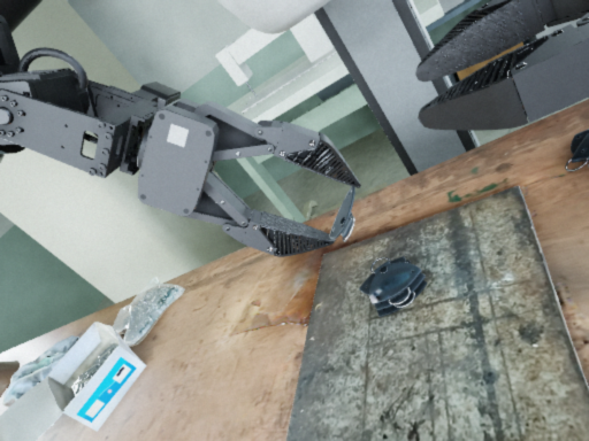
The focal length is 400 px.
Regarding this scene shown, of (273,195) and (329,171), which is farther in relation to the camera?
(273,195)

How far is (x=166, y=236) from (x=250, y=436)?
5.383 ft

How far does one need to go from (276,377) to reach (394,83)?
0.58 metres

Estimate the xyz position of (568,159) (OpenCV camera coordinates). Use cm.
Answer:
(27.0, -6.1, 39.6)

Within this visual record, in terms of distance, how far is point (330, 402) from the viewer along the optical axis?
1.100ft

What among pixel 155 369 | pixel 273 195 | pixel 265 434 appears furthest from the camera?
pixel 273 195

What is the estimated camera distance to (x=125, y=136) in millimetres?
307

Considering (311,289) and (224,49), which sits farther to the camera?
(224,49)

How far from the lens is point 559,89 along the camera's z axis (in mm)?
182

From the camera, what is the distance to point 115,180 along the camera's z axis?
1.77m

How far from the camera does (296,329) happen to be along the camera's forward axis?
451mm

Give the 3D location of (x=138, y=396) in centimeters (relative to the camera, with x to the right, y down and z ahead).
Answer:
(-21.0, 23.8, 54.1)

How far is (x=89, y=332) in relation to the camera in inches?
26.01

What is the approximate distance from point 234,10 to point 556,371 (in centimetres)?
53.5

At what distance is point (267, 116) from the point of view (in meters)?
1.49

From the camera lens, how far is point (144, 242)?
6.315 feet

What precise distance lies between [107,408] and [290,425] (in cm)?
33.5
